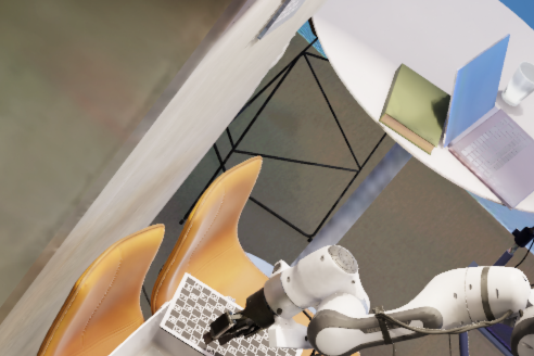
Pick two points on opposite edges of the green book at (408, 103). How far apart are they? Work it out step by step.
True size ≈ 15.3 cm
Endpoints: (388, 90), (442, 126)
Size in pixels = √((442 - 388)² + (126 - 90)²) = 65 px
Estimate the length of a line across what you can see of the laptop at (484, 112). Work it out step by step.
True size ≈ 35.7 cm
Endpoints: (465, 63), (520, 202)
Size in pixels = √((520 - 465)² + (202 - 63)²) = 149 px
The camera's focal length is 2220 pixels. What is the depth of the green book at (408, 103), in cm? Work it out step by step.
Distance from the camera = focal length × true size / size in pixels = 2220 × 15.3 / 65 = 522.6 cm
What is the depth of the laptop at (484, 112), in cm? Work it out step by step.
Distance from the camera = focal length × true size / size in pixels = 2220 × 35.7 / 149 = 531.9 cm
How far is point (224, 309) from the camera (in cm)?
467.9
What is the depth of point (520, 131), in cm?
543.3
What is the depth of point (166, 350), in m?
4.745
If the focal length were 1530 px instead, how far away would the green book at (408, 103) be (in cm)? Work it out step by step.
Distance from the camera = focal length × true size / size in pixels = 1530 × 15.3 / 65 = 360.1 cm
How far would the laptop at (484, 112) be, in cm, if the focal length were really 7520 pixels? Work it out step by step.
Distance from the camera = focal length × true size / size in pixels = 7520 × 35.7 / 149 = 1801.8 cm
